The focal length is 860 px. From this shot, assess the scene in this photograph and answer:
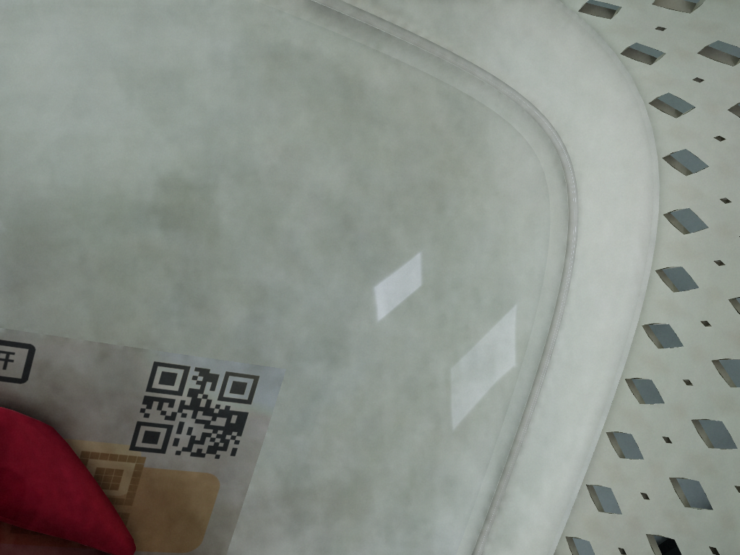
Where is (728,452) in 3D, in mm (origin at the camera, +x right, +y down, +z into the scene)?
(63, 31, 150)

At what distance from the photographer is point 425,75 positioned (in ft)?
0.465

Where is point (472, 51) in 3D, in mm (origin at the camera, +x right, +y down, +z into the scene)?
(17, -37, 140)

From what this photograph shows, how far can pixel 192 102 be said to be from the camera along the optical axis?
0.129 metres

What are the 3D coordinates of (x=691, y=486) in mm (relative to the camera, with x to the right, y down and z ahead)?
(128, 83, 341)

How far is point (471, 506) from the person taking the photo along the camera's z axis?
17.7cm

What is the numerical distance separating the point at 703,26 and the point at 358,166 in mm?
56

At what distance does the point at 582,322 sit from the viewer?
16.7 cm

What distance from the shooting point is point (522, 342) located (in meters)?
0.167

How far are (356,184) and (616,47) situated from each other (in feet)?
0.162

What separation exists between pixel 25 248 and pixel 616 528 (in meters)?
0.121

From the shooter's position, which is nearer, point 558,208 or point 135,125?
point 135,125

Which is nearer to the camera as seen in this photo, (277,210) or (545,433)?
(277,210)

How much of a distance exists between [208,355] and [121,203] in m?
0.029

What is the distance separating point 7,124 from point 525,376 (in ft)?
0.341

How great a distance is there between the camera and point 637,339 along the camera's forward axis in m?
0.168

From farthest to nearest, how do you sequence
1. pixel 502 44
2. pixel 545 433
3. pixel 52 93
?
pixel 545 433 → pixel 502 44 → pixel 52 93

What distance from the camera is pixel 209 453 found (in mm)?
145

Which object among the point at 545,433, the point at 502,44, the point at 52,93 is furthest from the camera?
the point at 545,433

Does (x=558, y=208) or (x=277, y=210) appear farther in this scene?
(x=558, y=208)

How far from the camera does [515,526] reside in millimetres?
179

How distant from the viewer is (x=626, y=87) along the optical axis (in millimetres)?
150
